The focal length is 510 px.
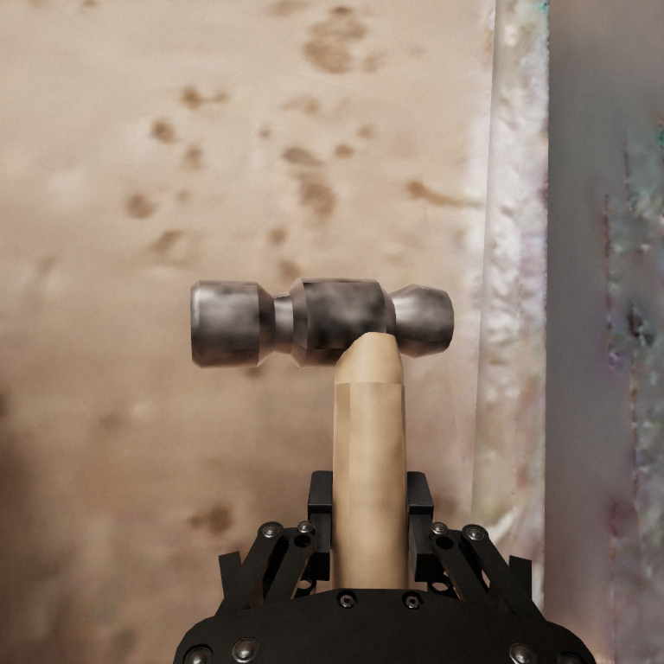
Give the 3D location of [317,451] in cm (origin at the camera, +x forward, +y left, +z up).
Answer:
(21.8, 0.6, -5.1)

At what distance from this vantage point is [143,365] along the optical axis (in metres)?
0.208

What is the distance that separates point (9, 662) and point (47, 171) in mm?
185

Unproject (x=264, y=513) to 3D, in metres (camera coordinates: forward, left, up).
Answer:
(0.207, 0.027, -0.073)

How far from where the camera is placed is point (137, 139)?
0.228 metres

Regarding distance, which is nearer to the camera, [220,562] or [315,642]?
[315,642]

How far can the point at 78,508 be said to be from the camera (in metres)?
0.191

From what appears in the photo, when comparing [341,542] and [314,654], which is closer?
[314,654]

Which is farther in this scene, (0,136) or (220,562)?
(0,136)

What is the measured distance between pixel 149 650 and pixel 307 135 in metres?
0.228

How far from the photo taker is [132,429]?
20.1cm

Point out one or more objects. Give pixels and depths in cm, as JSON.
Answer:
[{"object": "hammer", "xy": [340, 337], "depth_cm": 16.8}]

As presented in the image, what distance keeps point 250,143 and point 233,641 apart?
204mm

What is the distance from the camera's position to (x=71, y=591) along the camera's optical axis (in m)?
0.184

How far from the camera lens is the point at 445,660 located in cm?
11.0

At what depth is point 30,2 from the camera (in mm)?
229

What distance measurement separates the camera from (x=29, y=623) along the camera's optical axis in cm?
17.9

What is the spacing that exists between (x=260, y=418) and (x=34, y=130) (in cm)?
15.5
